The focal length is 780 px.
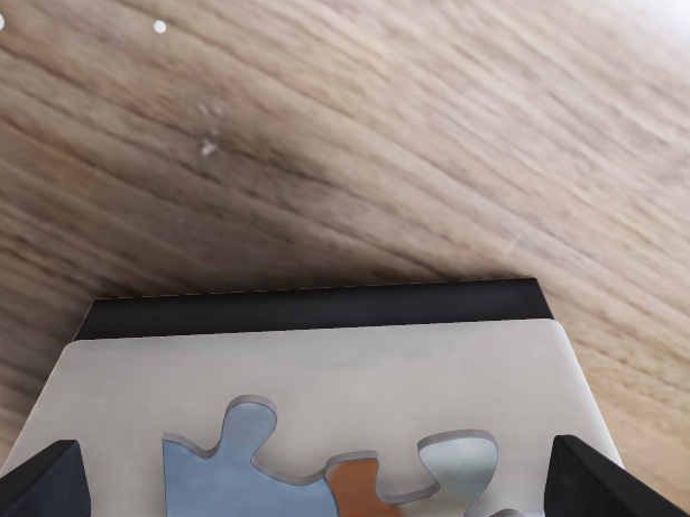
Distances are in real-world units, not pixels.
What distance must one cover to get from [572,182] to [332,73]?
0.06 metres

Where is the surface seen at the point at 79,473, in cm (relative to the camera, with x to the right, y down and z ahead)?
(-3.8, 3.1, 11.2)

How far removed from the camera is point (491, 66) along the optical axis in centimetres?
17.4

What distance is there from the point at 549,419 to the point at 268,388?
0.184 feet

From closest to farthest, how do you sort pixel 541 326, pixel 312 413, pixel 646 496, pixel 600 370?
pixel 646 496
pixel 312 413
pixel 541 326
pixel 600 370

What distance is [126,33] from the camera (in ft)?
0.56

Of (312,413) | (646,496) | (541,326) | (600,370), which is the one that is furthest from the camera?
(600,370)

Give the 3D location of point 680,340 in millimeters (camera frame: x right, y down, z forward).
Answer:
(90, 22, 209)

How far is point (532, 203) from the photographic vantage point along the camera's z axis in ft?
0.62

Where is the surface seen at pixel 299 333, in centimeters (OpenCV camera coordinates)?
(-1.0, 1.7, 17.8)

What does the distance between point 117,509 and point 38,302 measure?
0.279ft

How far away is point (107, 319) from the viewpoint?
0.627 feet

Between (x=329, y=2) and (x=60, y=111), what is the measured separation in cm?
6.6

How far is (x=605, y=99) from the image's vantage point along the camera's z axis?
0.18m

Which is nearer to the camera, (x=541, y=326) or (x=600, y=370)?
(x=541, y=326)

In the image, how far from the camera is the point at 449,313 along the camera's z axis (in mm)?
185

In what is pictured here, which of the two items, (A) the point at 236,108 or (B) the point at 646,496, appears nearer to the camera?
(B) the point at 646,496

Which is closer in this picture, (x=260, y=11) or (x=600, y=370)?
(x=260, y=11)

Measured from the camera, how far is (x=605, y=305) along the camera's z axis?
0.20 metres

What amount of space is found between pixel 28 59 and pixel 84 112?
0.62 inches

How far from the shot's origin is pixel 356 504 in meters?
0.12

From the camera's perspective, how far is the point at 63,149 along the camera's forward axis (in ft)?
0.60

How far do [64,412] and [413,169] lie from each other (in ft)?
0.31
